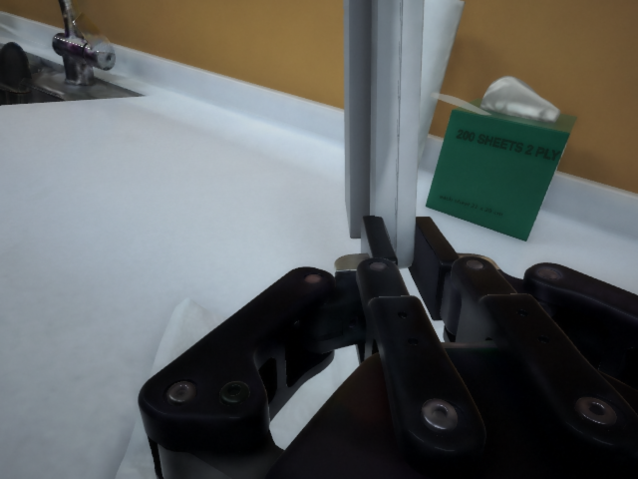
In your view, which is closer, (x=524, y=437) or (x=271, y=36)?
(x=524, y=437)

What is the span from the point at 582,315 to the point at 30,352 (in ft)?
0.84

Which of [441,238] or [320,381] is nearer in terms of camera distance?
[441,238]

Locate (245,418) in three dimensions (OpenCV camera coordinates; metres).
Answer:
(-0.013, 0.031, 0.077)

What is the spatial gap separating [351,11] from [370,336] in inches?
4.51

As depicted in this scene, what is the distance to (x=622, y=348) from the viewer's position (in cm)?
10.6

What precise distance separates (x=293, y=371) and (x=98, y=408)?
0.478 ft

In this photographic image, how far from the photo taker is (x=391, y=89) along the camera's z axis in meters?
0.15

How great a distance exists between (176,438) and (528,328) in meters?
0.07

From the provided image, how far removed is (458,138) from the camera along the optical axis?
1.558 ft

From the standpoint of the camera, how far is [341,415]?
8.0 cm

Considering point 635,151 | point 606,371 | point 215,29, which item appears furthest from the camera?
point 215,29

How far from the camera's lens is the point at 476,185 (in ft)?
1.58

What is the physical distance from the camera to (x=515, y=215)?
0.47 meters

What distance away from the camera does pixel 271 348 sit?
0.10 meters

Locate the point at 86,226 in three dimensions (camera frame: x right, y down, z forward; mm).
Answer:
(-188, -11, 364)

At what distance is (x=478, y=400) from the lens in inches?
3.26
